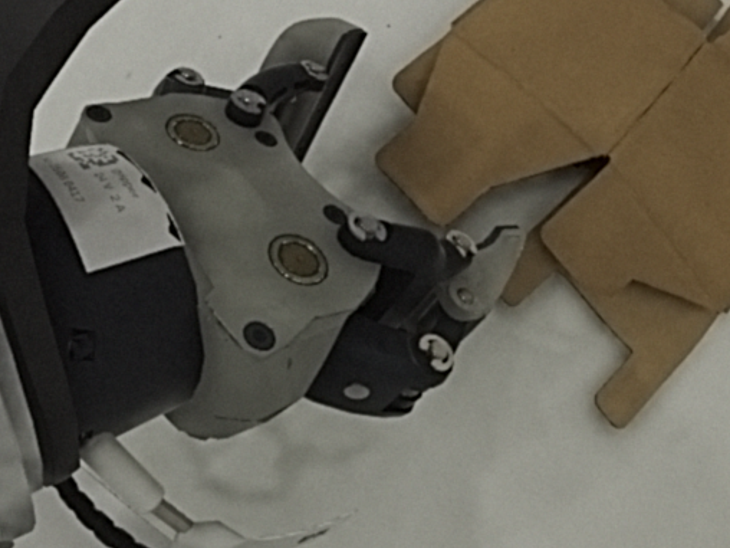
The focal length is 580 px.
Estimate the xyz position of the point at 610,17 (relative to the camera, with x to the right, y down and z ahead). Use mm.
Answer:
(101, -97, 204)

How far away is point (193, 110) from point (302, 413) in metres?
0.119

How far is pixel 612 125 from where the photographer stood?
0.194m

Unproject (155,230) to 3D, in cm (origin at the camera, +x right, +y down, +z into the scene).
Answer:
(-3.3, -0.7, 8.9)

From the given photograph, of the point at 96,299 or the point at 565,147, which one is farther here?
the point at 565,147

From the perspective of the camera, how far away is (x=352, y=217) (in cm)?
12.0

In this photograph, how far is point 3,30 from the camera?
56 mm

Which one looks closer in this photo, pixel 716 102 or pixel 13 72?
pixel 13 72

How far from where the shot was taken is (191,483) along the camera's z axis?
0.203 metres

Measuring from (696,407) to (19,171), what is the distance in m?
0.217

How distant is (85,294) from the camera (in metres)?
0.078

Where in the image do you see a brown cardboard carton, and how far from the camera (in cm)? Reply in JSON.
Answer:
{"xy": [729, 169], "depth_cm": 19.4}

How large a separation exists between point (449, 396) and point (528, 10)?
0.148 m

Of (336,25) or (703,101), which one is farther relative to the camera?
(703,101)

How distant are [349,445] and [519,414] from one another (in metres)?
0.060

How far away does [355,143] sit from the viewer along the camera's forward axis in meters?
0.228

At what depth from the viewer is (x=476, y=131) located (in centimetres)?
19.8

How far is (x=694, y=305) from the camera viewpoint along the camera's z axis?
195 millimetres
